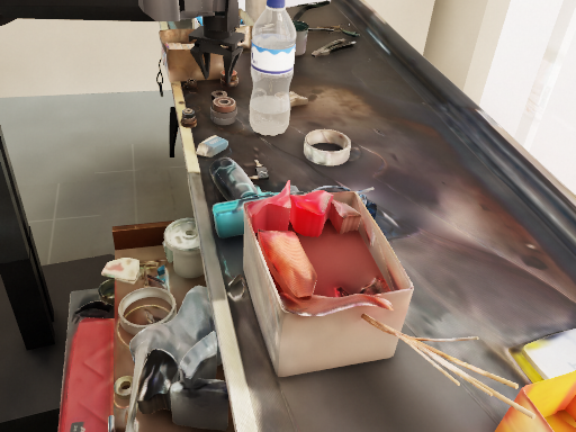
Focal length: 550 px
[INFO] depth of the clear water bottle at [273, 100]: 1.060 metres
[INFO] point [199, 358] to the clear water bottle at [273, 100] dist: 0.531 metres
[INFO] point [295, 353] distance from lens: 0.637 metres
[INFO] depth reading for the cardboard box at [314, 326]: 0.615 metres
